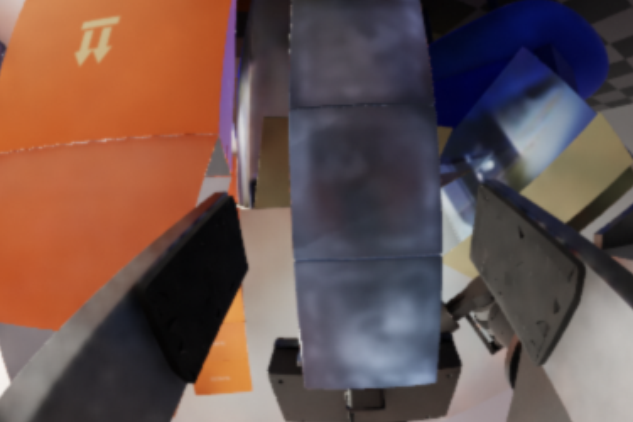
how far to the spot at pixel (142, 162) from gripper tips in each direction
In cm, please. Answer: Left by 13.9 cm, up by 0.1 cm and forward by 9.2 cm.
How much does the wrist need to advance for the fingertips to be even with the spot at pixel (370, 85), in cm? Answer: Approx. 1.7 cm.
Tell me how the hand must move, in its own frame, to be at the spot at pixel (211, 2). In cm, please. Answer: Left by 11.0 cm, up by 11.8 cm and forward by 15.6 cm.
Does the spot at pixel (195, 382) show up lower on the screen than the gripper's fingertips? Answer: Yes.
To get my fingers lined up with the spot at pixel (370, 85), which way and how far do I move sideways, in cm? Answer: Right by 0.4 cm.
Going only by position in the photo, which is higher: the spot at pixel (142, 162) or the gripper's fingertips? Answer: The spot at pixel (142, 162).
